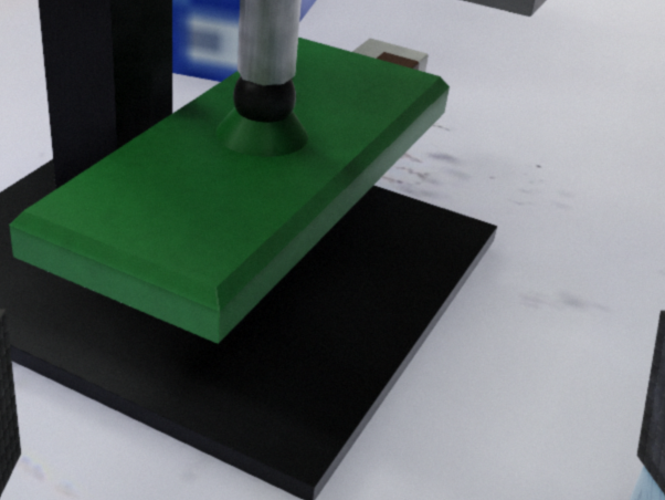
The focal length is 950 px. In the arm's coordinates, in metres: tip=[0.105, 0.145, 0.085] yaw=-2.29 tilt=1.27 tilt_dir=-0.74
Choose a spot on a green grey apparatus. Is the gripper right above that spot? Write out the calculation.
Green grey apparatus: at (276, 149)
Going straight down, the gripper lands: below the image
Error right in the image ~ -0.001 m
Error up in the image ~ 0.174 m
Image right, in the arm's axes = (cos(yaw), sin(yaw)) = (cos(-2.29), sin(-2.29)) = (-0.659, -0.752)
Image up, in the arm's axes = (-sin(yaw), cos(yaw)) = (0.752, -0.659)
Move = error right * image right + error up * image up = -0.001 * (-0.659, -0.752) + 0.174 * (0.752, -0.659) = (0.132, -0.114) m
New position = tip + move = (0.105, 0.145) + (0.132, -0.114) = (0.237, 0.031) m
Distance to move = sqrt(0.132**2 + (-0.114)**2) = 0.174 m
Lined up (within 0.02 m)? 0.174 >= 0.02, so no
